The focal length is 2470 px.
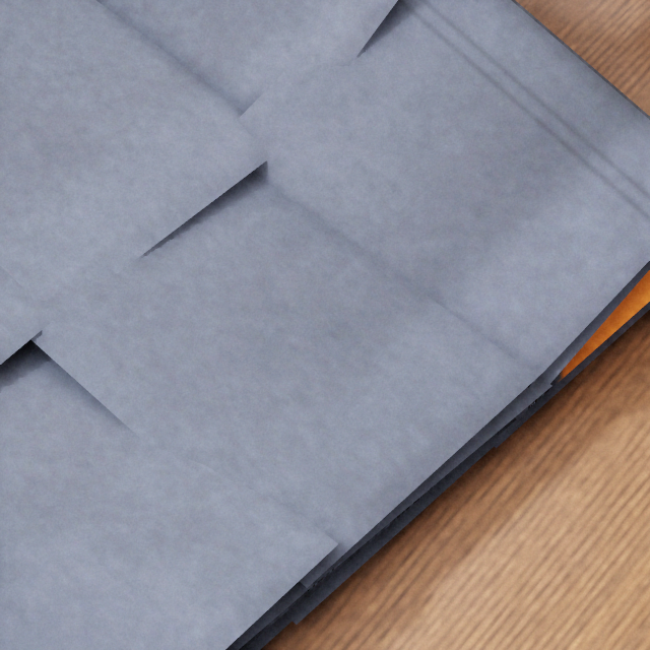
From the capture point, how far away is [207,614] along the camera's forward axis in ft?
1.68

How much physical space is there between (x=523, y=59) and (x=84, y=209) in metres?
0.11

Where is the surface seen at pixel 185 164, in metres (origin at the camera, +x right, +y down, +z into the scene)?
(-0.032, -0.037, 0.574)

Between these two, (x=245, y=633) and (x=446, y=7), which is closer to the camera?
(x=245, y=633)

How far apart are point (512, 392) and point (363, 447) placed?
0.129ft

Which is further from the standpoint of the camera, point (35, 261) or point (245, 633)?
point (35, 261)

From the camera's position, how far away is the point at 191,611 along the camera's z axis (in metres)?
0.51

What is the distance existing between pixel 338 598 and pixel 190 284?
7.9cm

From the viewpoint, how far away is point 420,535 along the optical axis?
1.807ft

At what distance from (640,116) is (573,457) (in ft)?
0.27

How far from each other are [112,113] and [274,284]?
60mm

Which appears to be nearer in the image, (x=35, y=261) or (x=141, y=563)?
(x=141, y=563)

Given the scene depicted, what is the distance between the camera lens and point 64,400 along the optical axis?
0.54 meters

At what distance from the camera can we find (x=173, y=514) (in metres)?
0.53

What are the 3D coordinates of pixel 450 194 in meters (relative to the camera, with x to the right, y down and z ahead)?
(0.029, -0.030, 0.572)

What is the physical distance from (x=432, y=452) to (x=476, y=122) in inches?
3.24

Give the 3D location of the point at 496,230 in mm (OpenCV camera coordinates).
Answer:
(39, -22, 570)

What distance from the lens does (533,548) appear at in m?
0.55

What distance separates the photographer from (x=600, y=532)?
0.56 metres

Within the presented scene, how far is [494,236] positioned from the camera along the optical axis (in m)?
0.57

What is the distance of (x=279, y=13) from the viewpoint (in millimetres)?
588
